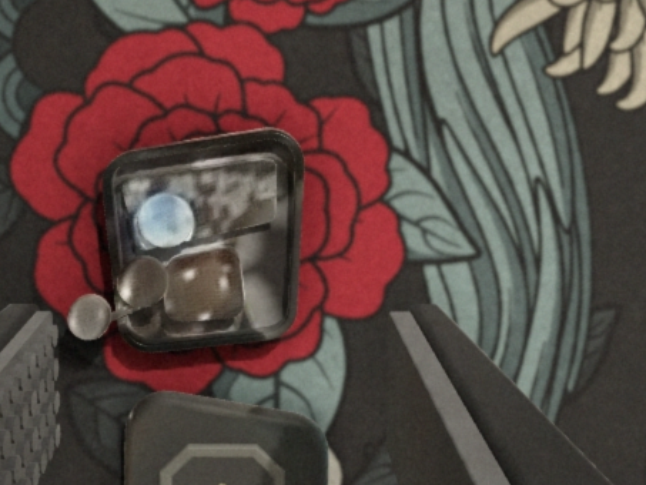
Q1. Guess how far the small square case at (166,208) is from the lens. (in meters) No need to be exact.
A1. 0.16

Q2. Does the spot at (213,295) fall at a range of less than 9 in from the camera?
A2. yep

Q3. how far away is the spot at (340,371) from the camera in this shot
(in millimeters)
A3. 172

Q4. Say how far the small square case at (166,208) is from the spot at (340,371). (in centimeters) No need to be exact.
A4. 5

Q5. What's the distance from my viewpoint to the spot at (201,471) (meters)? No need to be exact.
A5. 0.17

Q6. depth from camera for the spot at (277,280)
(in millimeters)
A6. 164

